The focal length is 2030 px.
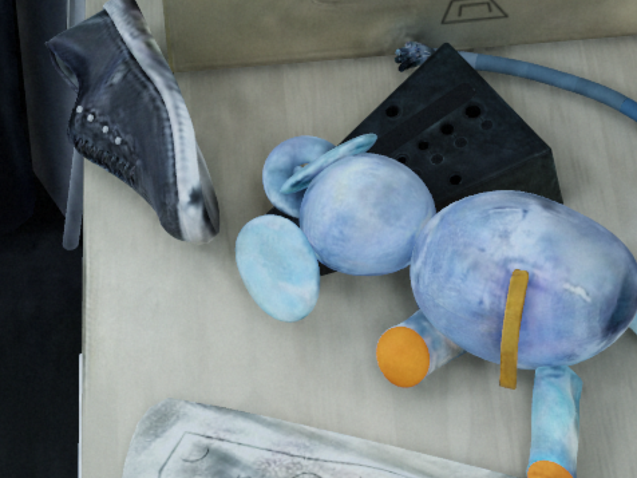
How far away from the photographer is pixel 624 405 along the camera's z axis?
133.6 centimetres

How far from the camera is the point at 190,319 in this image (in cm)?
139.7

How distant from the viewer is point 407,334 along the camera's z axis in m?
1.320

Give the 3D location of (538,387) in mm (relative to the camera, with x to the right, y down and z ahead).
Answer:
(140, 95, 1291)

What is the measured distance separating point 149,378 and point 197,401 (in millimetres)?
39

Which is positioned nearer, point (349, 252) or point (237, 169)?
point (349, 252)

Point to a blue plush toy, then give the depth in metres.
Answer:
[506,309], 1.239 metres

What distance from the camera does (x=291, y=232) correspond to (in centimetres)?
132.3

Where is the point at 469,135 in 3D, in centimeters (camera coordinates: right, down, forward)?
(10.6, -7.3, 143.5)

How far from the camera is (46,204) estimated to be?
262.7 cm

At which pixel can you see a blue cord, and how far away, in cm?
(482, 62), 152.2 cm

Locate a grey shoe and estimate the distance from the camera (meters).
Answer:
[103,62], 1.472 meters

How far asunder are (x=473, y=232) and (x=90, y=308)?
29.7 cm

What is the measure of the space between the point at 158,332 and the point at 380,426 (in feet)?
0.562

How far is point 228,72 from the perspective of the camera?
1543 mm

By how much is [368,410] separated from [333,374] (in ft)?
0.124

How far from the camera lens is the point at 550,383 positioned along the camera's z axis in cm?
129.0

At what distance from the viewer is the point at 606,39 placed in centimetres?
154.6

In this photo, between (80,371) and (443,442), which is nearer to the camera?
(443,442)

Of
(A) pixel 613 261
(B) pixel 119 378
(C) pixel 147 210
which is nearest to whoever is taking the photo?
(A) pixel 613 261
